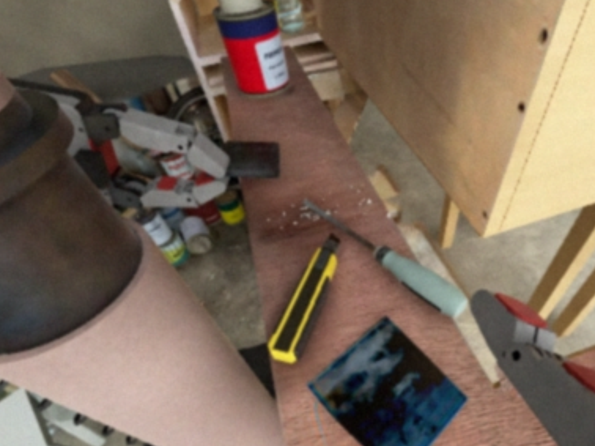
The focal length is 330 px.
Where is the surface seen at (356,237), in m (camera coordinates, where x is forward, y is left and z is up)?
(0.364, -0.072, -0.018)

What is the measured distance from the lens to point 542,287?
0.721 meters

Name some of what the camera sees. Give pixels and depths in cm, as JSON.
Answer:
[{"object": "thin dark rectangular plate", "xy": [244, 153], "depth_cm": 54.4}, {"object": "thin square sheet", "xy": [376, 383], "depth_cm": 25.1}]

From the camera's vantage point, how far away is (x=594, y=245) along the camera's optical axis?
0.585m

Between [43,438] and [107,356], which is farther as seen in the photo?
[43,438]

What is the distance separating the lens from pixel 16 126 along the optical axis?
0.242 meters

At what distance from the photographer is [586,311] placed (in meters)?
0.809

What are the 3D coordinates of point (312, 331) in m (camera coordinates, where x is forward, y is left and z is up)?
(0.302, -0.019, -0.103)

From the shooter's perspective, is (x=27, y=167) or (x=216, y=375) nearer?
(x=27, y=167)

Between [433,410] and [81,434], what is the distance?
1.088 m

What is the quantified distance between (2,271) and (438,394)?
0.302 metres

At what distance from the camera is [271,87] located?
0.698 metres

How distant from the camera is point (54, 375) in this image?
28.7 cm

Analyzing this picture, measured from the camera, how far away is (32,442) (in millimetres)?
739

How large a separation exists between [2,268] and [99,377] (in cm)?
12.0

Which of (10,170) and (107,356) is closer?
(10,170)

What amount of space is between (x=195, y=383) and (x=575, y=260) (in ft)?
2.479

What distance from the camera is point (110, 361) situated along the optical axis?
299mm
